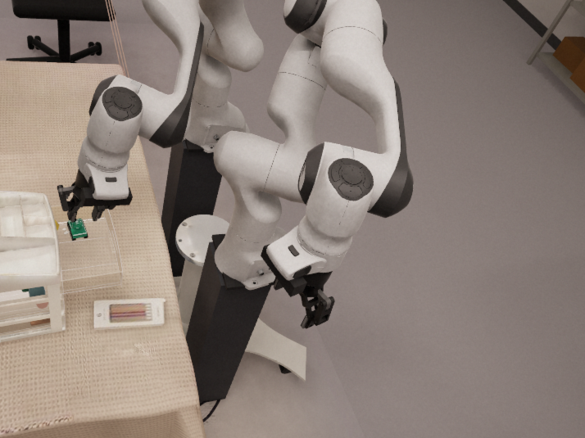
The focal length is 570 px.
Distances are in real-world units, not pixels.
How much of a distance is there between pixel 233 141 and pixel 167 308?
429 mm

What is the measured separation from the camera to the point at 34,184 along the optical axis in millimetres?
1456

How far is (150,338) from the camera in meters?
1.257

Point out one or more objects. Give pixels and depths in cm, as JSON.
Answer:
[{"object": "green toy tank", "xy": [79, 232], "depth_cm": 121.5}]

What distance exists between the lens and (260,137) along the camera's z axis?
1.207 metres

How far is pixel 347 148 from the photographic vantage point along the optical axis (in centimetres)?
90.5

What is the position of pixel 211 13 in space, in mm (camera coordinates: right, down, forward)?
(-198, -503, 1390)

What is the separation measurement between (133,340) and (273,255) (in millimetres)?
528

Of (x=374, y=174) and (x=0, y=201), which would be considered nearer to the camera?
(x=374, y=174)

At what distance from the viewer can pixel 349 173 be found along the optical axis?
2.669ft

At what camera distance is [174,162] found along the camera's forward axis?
1.841 m

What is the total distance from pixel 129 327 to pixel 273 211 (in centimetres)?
41.3

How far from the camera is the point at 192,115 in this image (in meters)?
1.662

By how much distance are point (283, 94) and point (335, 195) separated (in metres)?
0.449

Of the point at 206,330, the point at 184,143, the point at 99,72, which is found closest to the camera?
the point at 206,330

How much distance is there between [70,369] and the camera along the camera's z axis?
3.818 feet

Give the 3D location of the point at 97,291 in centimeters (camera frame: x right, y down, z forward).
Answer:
(-44.8, 16.8, 129.9)

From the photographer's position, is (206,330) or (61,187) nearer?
(61,187)
